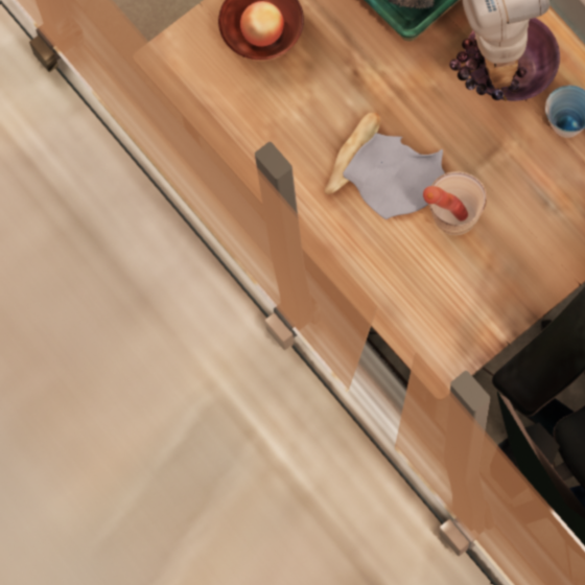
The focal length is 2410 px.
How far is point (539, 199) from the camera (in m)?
4.007
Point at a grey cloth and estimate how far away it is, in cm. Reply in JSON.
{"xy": [403, 185], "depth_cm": 399.7}
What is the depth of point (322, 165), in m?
4.023
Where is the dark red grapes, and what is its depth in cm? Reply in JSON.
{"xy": [465, 72], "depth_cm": 395.3}
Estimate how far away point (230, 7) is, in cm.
406.7
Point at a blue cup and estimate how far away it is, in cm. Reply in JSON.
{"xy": [569, 117], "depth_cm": 404.9}
